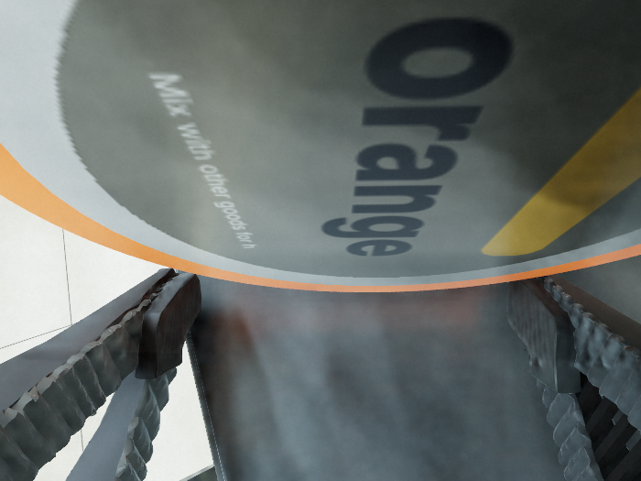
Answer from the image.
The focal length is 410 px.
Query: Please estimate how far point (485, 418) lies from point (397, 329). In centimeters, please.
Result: 2.9 centimeters
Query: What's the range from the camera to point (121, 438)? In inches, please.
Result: 3.6 inches
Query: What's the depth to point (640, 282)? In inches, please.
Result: 4.5 inches
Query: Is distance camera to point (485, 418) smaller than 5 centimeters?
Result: No
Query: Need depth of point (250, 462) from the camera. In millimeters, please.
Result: 102 millimeters
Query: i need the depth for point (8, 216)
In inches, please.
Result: 61.4 inches
